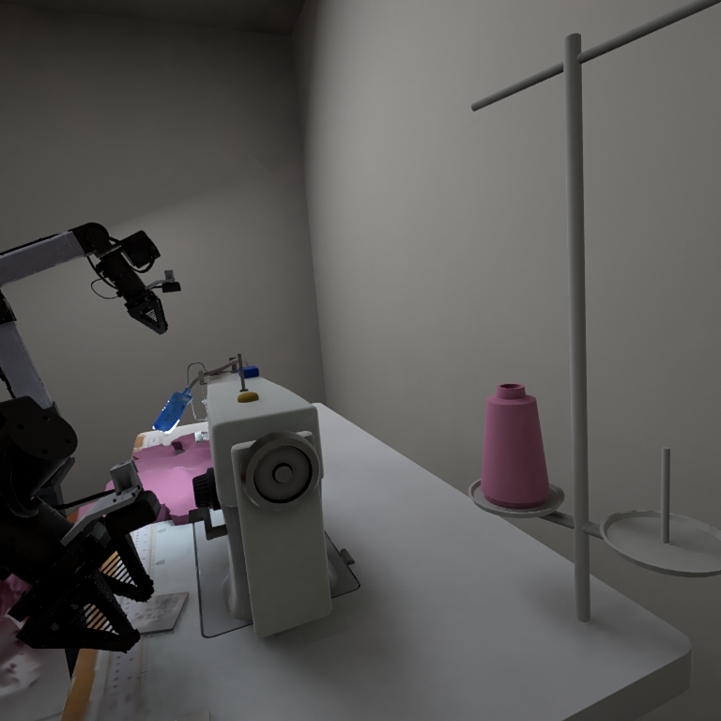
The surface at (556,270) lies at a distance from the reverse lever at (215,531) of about 0.99 m.
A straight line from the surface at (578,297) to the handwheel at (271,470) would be 0.32 m long.
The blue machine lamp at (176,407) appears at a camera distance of 0.75 m.
